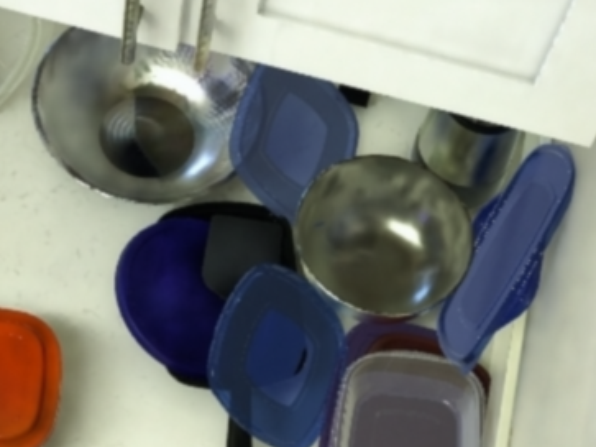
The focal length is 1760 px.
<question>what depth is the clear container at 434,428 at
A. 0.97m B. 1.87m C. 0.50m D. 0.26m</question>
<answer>B</answer>
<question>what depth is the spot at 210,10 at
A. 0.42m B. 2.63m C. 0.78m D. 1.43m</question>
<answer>D</answer>
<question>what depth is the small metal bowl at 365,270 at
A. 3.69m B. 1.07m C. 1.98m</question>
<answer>C</answer>
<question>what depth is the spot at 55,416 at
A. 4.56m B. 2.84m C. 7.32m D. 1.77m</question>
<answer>D</answer>
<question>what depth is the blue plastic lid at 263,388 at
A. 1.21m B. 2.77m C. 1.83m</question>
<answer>C</answer>
